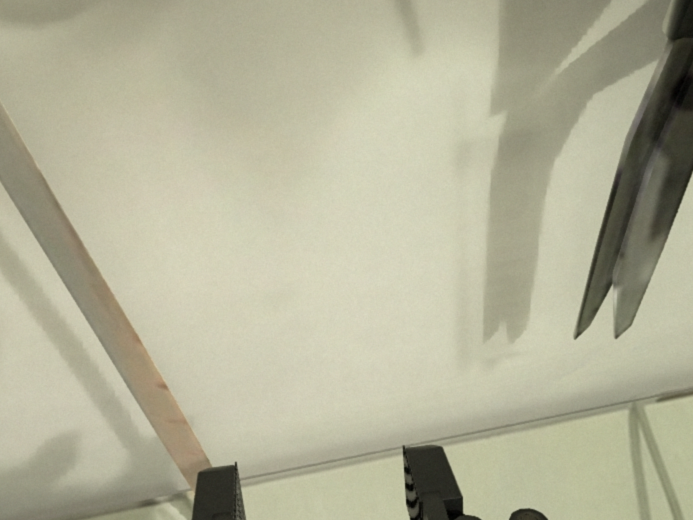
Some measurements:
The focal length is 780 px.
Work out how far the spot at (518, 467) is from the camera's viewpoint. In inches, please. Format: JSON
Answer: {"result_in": 15.4}
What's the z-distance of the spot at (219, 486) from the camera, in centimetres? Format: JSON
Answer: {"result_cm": 16.5}
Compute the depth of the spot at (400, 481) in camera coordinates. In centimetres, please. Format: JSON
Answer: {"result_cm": 38.7}
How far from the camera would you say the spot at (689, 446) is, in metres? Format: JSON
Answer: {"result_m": 0.397}
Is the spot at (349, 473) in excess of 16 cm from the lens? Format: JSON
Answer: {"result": true}
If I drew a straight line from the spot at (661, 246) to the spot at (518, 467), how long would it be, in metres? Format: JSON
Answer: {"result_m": 0.191}
